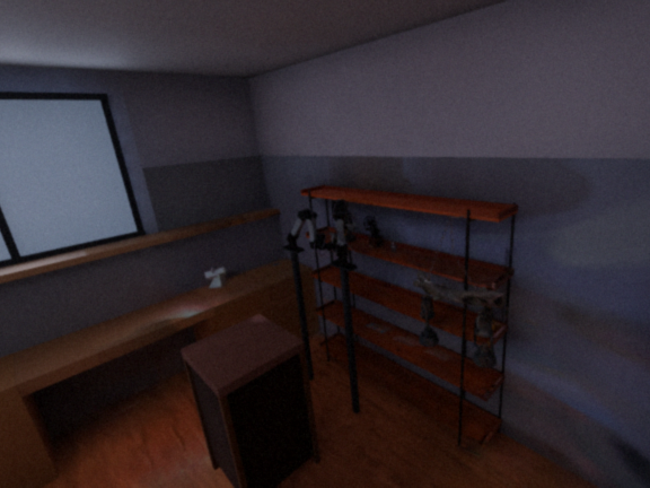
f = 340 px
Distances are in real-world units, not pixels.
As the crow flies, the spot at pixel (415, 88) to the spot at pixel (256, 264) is 8.5 ft.
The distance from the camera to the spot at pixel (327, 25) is 6.7 ft.
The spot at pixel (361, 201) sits 8.4 ft from the camera.
